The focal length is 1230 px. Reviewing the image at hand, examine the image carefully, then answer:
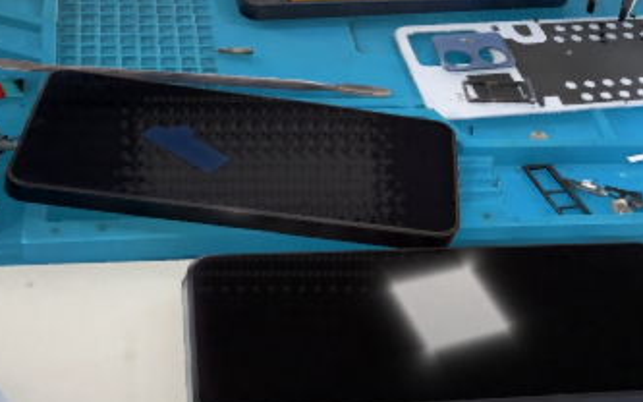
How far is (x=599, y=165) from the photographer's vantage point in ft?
1.669

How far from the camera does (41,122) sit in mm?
469

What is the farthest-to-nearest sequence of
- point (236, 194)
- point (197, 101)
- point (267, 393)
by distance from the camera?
point (197, 101), point (236, 194), point (267, 393)

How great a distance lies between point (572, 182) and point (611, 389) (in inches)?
4.63

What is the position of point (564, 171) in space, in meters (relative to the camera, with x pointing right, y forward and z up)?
(0.100, 0.504, 0.012)

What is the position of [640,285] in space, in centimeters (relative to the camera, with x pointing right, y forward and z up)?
(11.5, 43.7, -3.0)

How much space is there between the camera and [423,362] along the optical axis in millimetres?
401

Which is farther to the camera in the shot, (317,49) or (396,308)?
(317,49)

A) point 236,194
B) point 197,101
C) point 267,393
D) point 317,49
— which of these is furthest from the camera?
point 317,49

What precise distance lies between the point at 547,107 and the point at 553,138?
1.6 cm

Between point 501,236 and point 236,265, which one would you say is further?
point 501,236

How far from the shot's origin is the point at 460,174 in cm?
49.1

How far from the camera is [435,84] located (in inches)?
20.99

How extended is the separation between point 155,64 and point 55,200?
0.353 feet

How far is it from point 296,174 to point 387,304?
68 mm

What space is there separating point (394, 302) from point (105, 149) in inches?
4.86

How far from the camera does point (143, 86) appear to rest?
49.2 cm

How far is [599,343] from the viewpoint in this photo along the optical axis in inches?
16.29

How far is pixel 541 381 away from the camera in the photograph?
398 mm

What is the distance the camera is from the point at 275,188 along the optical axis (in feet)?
1.484

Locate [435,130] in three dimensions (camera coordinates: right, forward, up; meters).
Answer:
(0.045, 0.488, 0.028)

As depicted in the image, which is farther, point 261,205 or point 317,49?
point 317,49

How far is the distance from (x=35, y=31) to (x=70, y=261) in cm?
14.2
